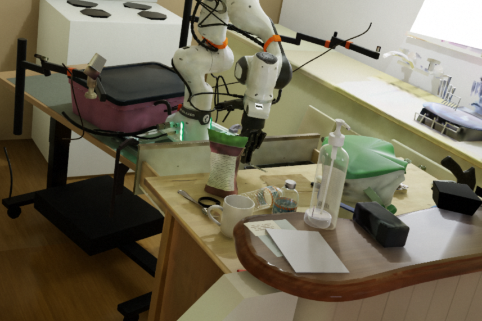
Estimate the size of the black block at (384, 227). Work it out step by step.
Actual size ≈ 15.0 cm
Opposite edges: (356, 203), (404, 244)
Size in pixels = √((404 − 356)² + (244 − 203)²) = 63 px
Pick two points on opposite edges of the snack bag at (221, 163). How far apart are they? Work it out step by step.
Actual size ≈ 19.1 cm
Opposite edges: (216, 195), (227, 135)
Size in pixels = √((227 − 216)² + (195 − 135)²) = 61 px
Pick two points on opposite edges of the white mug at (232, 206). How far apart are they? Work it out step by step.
Actual size ≈ 10.4 cm
Opposite edges: (218, 225), (242, 195)
Size in pixels = √((242 − 218)² + (225 − 195)²) = 38 px
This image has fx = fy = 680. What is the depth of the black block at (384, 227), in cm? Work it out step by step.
Depth = focal length × actual size ÷ size in pixels = 680 × 15.0 ÷ 63 = 161.9 cm
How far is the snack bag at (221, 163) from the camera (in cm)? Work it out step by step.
Depth = focal length × actual size ÷ size in pixels = 680 × 19.1 ÷ 61 = 212.9 cm
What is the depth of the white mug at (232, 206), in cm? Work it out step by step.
Depth = focal length × actual size ÷ size in pixels = 680 × 10.4 ÷ 38 = 186.1 cm
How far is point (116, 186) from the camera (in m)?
2.617
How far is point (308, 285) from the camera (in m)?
1.376
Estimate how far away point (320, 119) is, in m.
3.536
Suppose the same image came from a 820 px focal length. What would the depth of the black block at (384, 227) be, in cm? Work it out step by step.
Depth = focal length × actual size ÷ size in pixels = 820 × 15.0 ÷ 63 = 195.2 cm
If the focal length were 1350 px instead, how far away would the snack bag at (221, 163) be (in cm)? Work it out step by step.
Depth = focal length × actual size ÷ size in pixels = 1350 × 19.1 ÷ 61 = 422.7 cm
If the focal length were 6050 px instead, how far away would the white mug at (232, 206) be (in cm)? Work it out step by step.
Depth = focal length × actual size ÷ size in pixels = 6050 × 10.4 ÷ 38 = 1655.8 cm
